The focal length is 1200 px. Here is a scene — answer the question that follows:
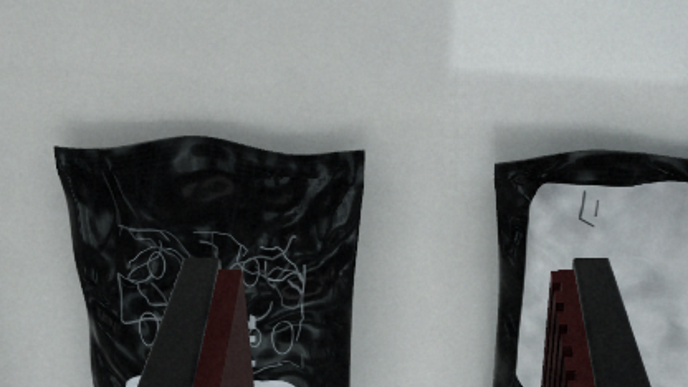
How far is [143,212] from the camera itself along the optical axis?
299mm

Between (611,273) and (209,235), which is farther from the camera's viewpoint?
(209,235)

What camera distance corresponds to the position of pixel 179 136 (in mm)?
298

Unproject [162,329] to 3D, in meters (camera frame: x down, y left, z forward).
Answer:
(0.016, 0.022, 0.144)

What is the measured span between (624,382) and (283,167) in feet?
0.56

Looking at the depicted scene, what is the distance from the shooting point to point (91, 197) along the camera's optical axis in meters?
0.30

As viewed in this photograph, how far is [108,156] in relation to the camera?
0.30m

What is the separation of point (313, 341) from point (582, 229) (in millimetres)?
74

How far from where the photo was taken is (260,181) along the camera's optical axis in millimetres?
298

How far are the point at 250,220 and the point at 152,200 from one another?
0.03m

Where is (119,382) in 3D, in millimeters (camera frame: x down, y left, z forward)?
(50, 59, 316)

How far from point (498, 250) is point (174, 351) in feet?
0.56

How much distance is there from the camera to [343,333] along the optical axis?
1.014 feet

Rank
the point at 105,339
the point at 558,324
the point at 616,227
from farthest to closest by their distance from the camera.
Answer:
the point at 105,339 → the point at 616,227 → the point at 558,324

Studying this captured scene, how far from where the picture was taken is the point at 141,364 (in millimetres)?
309

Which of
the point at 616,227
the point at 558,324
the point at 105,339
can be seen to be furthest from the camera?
the point at 105,339

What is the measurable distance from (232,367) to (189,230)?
156mm

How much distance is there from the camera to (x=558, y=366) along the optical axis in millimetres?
144

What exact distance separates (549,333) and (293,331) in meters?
0.15

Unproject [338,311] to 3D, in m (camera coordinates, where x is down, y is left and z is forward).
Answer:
(0.030, 0.001, 0.304)

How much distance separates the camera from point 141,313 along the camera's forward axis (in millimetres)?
307

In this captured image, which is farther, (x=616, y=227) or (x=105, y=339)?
(x=105, y=339)
